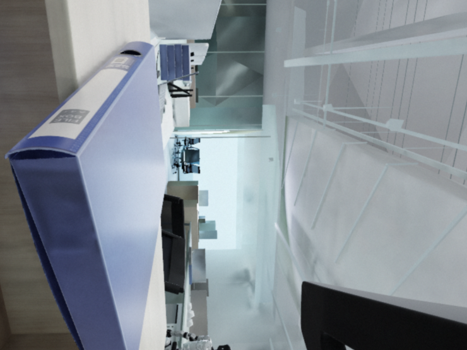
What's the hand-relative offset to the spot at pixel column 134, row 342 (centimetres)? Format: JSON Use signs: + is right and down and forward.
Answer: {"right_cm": -4.9, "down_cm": 14.2, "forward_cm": 18.4}
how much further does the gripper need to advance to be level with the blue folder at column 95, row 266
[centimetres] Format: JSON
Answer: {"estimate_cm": 11.1}
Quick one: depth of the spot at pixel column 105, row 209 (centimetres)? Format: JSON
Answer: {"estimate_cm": 20.1}
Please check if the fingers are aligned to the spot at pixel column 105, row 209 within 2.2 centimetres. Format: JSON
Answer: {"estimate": false}
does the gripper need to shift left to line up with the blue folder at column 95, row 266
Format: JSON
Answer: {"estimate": true}
